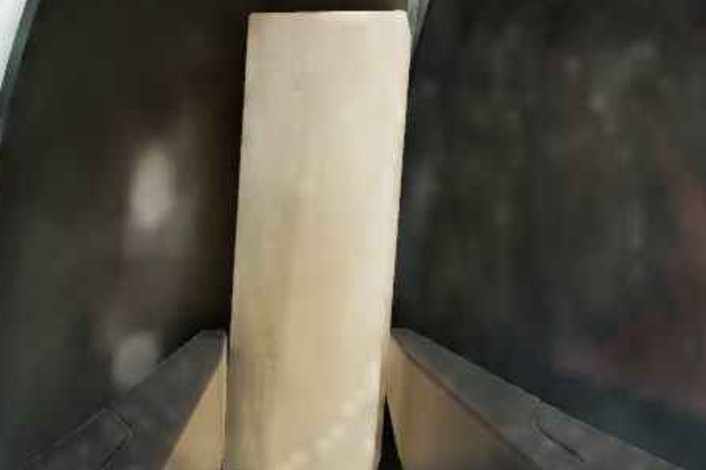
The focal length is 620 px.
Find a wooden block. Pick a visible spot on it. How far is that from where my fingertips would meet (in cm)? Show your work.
Where the fingertips would meet: at (302, 358), depth: about 11.2 cm
Wooden block: at (301, 201), depth: about 9.6 cm
Forward = object depth - fingertip depth = 9.6 - 11.2 = -1.6 cm
Right of the fingertips: about -0.1 cm
Down from the fingertips: about -2.8 cm
Distance = sqrt(forward^2 + right^2 + down^2) = sqrt((-1.6)^2 + (-0.1)^2 + (-2.8)^2) = 3.2 cm
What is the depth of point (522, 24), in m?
0.119
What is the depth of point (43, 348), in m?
0.088
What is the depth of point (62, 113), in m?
0.086
